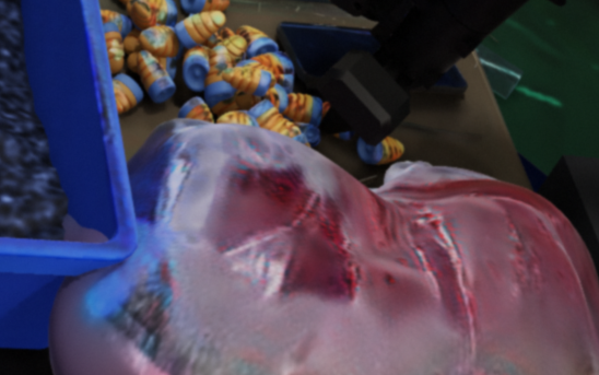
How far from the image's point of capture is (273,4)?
139.8cm

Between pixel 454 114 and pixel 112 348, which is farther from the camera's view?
pixel 454 114

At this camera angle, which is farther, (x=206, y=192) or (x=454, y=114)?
(x=454, y=114)

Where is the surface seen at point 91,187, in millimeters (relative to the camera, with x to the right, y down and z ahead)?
(-127, 0, 1047)

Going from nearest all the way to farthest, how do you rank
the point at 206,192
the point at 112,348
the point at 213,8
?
the point at 112,348, the point at 206,192, the point at 213,8

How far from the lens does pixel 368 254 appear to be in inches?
41.67

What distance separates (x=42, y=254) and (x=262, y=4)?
48.3 cm

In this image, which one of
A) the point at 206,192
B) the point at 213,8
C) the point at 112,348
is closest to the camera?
the point at 112,348

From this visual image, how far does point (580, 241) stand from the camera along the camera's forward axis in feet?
3.859

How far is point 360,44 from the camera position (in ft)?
4.542

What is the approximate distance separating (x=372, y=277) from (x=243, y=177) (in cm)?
10.7

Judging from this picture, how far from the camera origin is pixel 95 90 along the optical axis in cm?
107.1

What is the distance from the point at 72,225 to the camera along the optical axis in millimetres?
1060

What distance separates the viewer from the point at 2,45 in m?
1.205

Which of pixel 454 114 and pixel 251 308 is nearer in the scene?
pixel 251 308

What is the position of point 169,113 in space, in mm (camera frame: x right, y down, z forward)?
(-96, -55, 1267)

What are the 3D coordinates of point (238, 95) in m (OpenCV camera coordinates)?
(-0.045, -0.068, 1.268)

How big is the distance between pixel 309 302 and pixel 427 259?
0.340 ft

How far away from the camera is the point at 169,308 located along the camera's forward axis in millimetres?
956

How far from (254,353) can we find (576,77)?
1.873 metres

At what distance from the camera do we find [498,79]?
2.610 meters

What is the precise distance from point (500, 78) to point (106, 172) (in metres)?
1.643

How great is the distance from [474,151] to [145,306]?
18.85 inches
